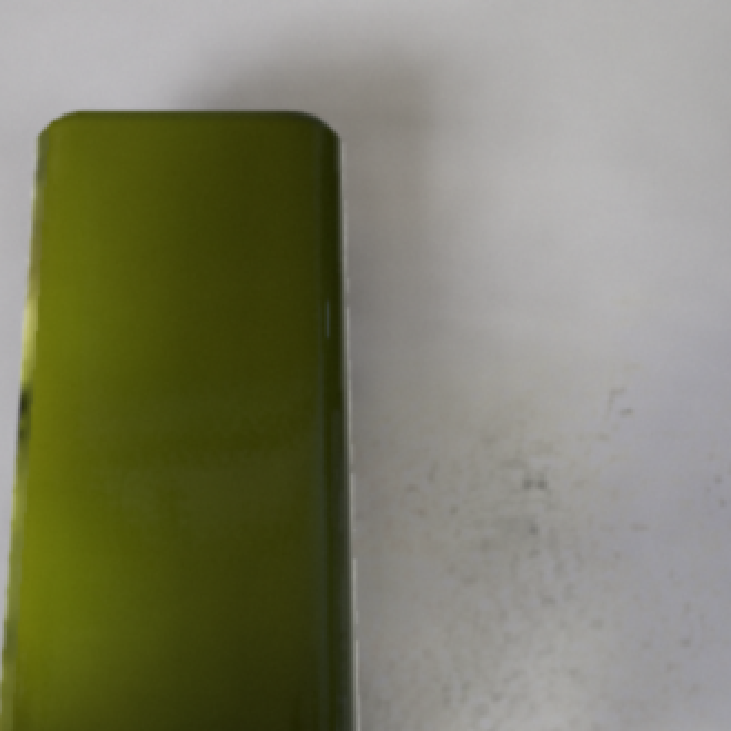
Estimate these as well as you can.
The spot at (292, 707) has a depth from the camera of 6.9 in.
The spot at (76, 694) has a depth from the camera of 6.8 in.
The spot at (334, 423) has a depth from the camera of 7.4 in.
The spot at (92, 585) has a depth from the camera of 6.9 in.
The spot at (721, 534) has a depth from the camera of 9.7 in.
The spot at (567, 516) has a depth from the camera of 9.6 in.
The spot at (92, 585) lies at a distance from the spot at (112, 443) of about 0.9 in.
